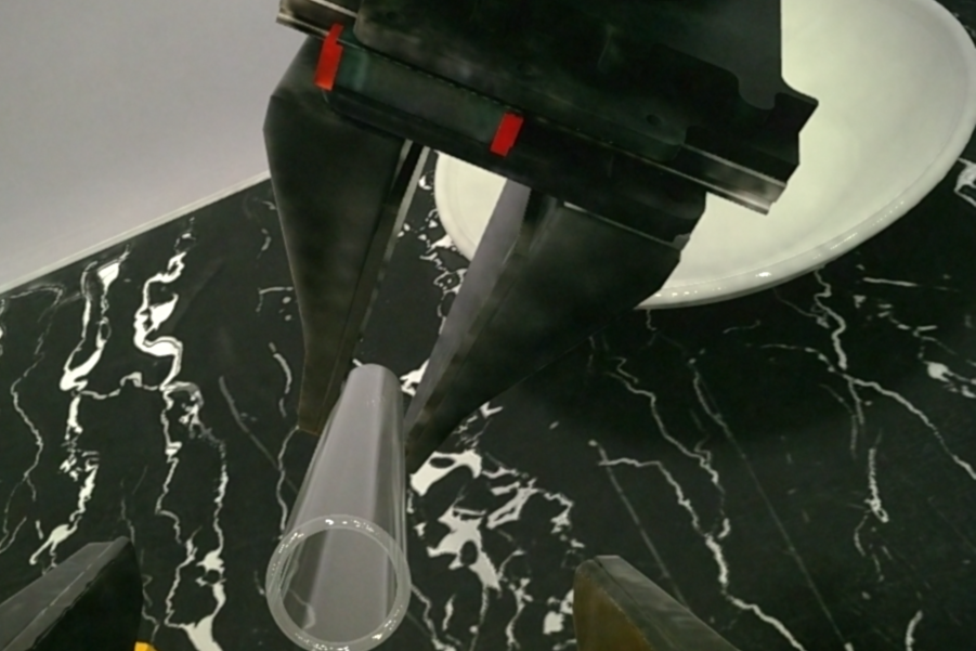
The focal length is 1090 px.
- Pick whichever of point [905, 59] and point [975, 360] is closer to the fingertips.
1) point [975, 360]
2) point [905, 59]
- 1) point [975, 360]
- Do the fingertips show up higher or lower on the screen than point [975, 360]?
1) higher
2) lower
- 2) lower
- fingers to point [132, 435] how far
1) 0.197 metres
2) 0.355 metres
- 2) 0.355 metres
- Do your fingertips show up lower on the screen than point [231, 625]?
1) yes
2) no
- 2) no
